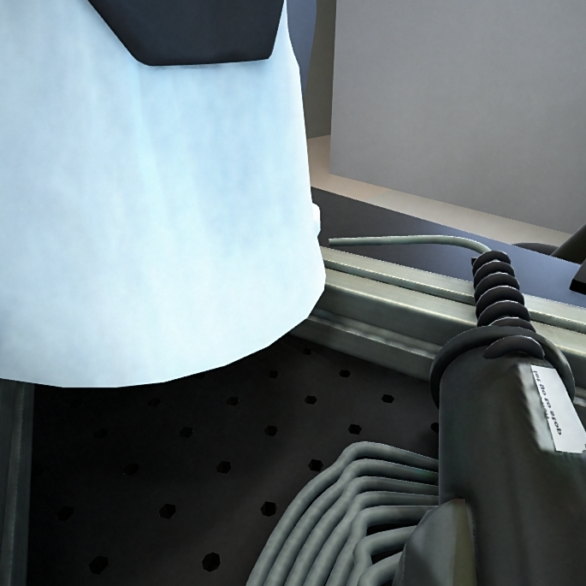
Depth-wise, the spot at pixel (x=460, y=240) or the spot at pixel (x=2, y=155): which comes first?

spot at pixel (x=2, y=155)

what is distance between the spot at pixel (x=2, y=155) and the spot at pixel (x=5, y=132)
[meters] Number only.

0.006

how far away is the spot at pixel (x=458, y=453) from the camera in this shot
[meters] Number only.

0.132

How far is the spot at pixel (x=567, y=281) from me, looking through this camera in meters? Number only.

0.328

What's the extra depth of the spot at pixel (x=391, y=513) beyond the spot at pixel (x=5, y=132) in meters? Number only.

0.034

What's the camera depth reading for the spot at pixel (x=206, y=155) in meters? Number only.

0.121

